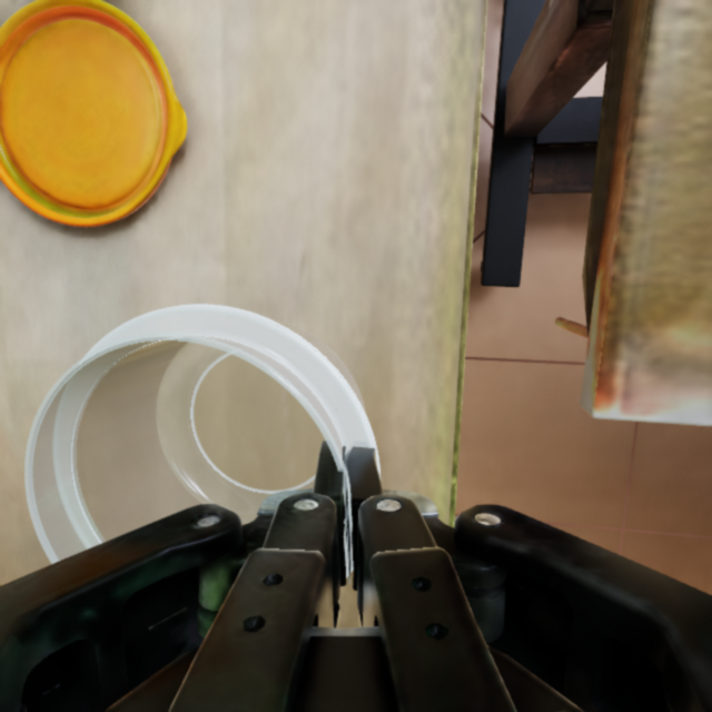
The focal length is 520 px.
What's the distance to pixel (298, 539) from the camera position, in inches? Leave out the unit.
3.5
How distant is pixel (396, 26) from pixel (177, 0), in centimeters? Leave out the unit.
8.0
